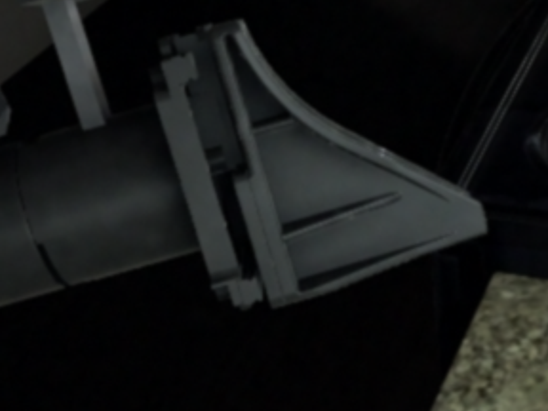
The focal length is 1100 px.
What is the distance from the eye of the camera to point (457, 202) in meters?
0.404

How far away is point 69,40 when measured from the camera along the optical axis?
1.302ft

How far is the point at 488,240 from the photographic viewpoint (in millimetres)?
928

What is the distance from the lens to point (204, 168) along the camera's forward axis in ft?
1.240

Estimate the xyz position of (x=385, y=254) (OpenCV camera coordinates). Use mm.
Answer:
(41, 18, 405)

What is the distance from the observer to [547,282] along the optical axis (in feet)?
3.039

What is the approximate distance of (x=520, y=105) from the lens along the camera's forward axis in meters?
1.062

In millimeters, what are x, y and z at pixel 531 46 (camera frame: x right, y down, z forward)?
(271, -167, 1143)

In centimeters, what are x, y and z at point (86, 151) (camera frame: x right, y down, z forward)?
(-6.6, -1.9, 39.4)

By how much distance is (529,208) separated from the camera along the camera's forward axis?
0.909 metres

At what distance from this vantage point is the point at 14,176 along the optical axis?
15.50 inches

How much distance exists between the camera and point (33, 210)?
0.390 metres
